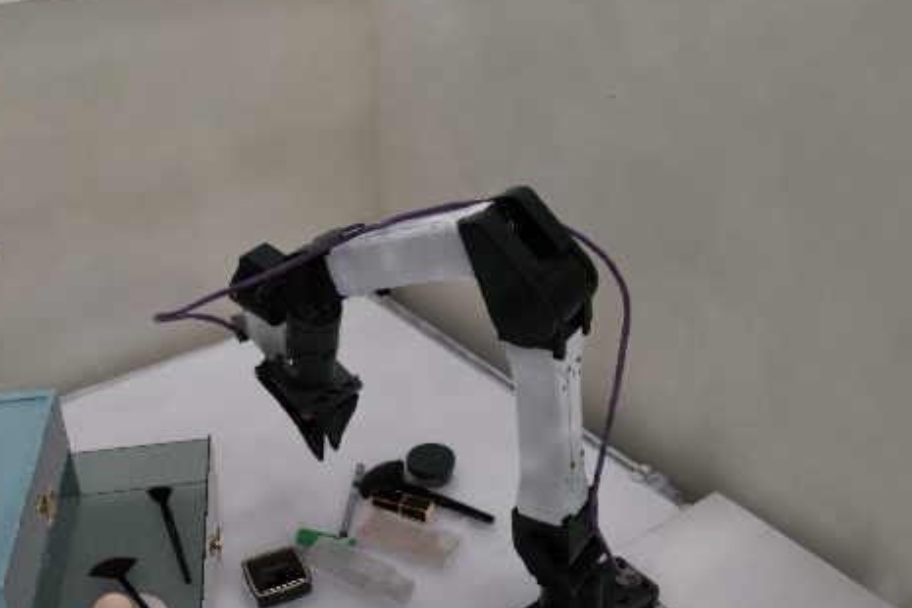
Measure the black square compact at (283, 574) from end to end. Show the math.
Physical size ≈ 7.0 cm
Opposite edges: (247, 588), (307, 565)
Size in the image = √((307 - 247)² + (588 - 565)²) = 64 px
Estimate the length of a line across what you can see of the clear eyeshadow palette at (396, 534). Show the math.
Physical size ≈ 12.8 cm
Opposite edges: (357, 521), (456, 554)
Size in the image = √((456 - 357)² + (554 - 521)²) = 104 px
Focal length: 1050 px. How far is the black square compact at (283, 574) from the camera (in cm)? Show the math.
Depth = focal length × physical size / size in the image = 1050 × 7.0 / 64 = 114.8 cm
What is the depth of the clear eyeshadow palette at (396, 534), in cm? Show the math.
Depth = focal length × physical size / size in the image = 1050 × 12.8 / 104 = 129.2 cm
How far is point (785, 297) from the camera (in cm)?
111.0
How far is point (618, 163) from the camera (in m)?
1.25
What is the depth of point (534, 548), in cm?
101.0
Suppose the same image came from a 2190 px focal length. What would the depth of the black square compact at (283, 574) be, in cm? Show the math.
Depth = focal length × physical size / size in the image = 2190 × 7.0 / 64 = 239.5 cm
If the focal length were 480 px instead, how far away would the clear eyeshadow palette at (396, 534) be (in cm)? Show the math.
Depth = focal length × physical size / size in the image = 480 × 12.8 / 104 = 59.1 cm
